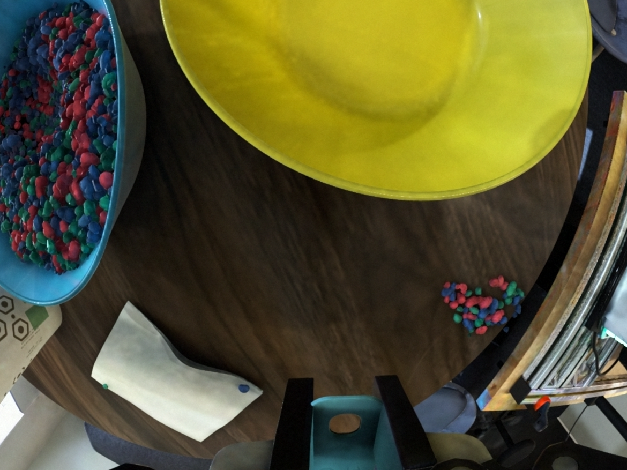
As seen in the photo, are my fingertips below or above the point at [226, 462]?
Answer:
In the photo, the fingertips are above the point at [226, 462].
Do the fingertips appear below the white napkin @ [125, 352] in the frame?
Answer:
Yes.
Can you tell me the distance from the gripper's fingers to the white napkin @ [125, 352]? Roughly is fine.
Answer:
My estimate: 19 cm.
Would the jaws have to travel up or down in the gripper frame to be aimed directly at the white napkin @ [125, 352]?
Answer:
It's down.
